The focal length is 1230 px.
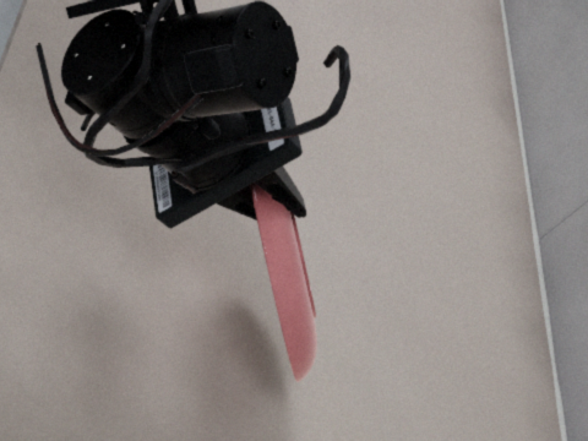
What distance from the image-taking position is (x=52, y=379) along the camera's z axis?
0.808m

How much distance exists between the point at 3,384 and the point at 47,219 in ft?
0.504

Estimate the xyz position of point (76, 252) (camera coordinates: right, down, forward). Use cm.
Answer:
(-15.8, 2.4, 89.2)

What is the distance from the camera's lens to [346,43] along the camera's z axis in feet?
4.393

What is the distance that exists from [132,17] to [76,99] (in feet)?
0.185

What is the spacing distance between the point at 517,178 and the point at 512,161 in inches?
1.09

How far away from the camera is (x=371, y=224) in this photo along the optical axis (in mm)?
1156

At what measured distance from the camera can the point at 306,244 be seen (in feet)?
3.522

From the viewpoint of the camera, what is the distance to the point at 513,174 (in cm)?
140.1

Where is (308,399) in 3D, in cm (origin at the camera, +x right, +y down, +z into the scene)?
(1.1, 13.9, 95.3)

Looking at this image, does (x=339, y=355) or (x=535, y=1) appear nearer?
(x=339, y=355)

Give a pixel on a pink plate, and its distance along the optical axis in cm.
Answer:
[292,275], 79.6 cm

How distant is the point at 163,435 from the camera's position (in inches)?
33.03

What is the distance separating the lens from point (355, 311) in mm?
1059

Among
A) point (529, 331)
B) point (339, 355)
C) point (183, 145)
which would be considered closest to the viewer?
point (183, 145)

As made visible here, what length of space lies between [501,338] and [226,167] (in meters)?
0.515

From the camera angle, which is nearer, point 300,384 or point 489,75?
point 300,384

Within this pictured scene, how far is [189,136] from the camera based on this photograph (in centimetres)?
71.9
